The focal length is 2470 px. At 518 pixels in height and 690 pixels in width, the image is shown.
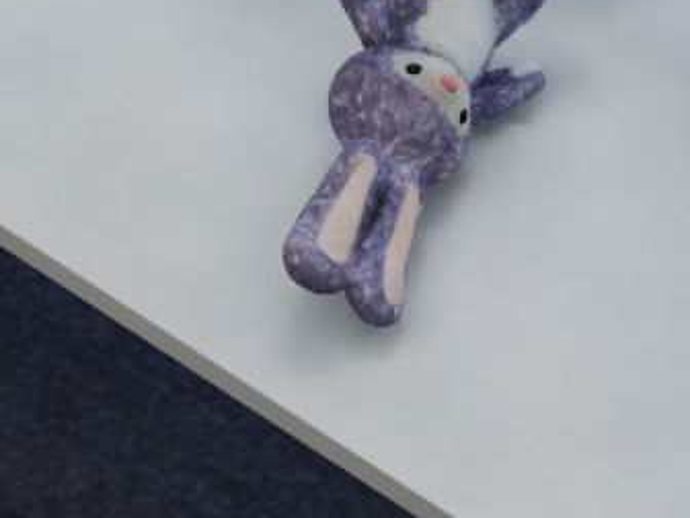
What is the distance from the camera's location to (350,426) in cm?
177.3

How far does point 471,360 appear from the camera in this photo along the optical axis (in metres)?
1.82

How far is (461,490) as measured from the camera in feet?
5.67

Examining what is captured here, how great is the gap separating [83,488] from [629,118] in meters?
0.95

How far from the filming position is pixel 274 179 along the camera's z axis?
6.422 ft

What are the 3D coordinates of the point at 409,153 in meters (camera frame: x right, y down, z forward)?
(0.050, -0.081, 1.890)

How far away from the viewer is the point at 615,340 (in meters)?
1.83

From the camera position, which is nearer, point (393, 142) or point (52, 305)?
point (393, 142)

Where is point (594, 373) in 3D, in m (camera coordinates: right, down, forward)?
(0.182, 0.083, 1.807)

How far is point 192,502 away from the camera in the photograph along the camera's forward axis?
269.3 cm

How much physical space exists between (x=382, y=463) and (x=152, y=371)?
3.648 ft

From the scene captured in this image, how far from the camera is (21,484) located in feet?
8.90

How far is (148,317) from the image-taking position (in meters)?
1.85

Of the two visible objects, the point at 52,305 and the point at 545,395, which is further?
the point at 52,305

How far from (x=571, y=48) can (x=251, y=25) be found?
272 mm

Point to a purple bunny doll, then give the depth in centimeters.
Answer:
[399,81], 188.9 centimeters

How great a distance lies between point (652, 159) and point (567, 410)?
279 millimetres

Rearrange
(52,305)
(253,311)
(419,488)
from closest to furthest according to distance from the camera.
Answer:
1. (419,488)
2. (253,311)
3. (52,305)
